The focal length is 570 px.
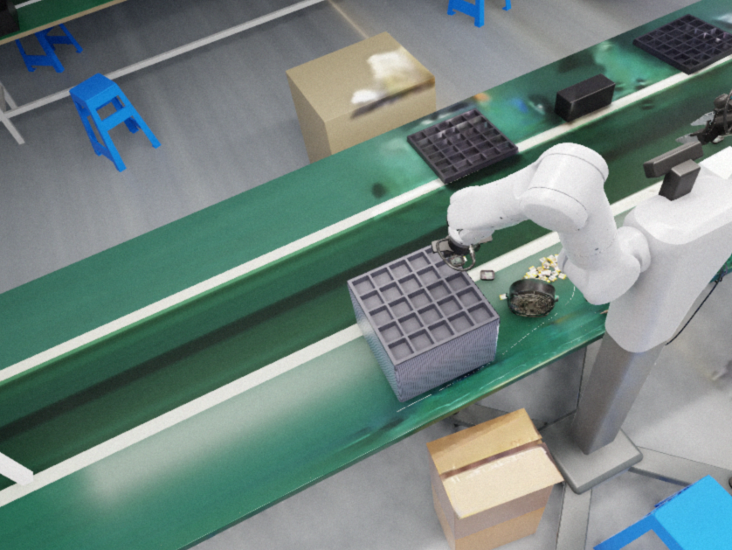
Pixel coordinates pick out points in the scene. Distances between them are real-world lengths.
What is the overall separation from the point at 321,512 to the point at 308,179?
4.070 ft

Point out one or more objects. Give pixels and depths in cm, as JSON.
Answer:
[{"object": "black tray", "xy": [695, 47], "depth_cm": 228.8}, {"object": "cardboard box", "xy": [501, 455], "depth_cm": 155.4}, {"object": "black rectangular block", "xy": [597, 90], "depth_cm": 209.9}, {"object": "grey compartment tray", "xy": [436, 315], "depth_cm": 144.4}]

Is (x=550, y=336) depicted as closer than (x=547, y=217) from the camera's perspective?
No

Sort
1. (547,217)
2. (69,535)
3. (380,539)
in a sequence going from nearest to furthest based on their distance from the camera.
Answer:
(547,217) → (69,535) → (380,539)

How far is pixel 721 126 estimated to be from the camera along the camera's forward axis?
1482mm

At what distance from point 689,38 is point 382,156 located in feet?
4.351

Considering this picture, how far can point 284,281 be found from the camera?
1844 mm

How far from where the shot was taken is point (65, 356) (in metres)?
1.769

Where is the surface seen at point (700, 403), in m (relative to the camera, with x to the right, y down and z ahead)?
(1.277, 0.493, 2.173)

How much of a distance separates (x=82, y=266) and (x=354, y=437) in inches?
47.27

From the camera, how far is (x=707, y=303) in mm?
2447

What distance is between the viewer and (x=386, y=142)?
7.262 ft

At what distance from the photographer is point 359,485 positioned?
7.029 ft

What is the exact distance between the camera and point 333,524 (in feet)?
6.769

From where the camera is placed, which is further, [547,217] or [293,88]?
[293,88]

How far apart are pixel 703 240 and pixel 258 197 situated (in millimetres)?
1475

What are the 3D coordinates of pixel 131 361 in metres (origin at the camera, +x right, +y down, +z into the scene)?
(-0.713, 0.264, 1.722)

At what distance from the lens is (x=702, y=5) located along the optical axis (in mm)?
2500
